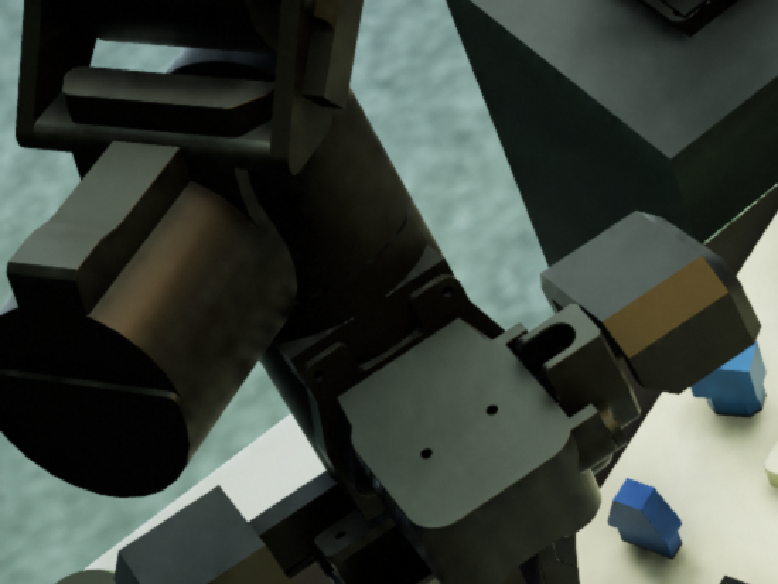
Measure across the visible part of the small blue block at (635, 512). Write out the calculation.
True size ≈ 2.2 cm
Opposite edges: (612, 504), (678, 529)
Apparent size = √((678 - 612)² + (529 - 504)²) = 71 px
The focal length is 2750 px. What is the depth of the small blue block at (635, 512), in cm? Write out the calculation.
Distance = focal length · true size / apparent size = 2750 · 2.2 / 71 = 85.2 cm
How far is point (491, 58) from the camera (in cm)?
103.0
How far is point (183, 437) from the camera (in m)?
0.639
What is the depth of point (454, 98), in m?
2.061
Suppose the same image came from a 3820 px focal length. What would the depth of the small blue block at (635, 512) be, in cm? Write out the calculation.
Distance = focal length · true size / apparent size = 3820 · 2.2 / 71 = 118.4 cm
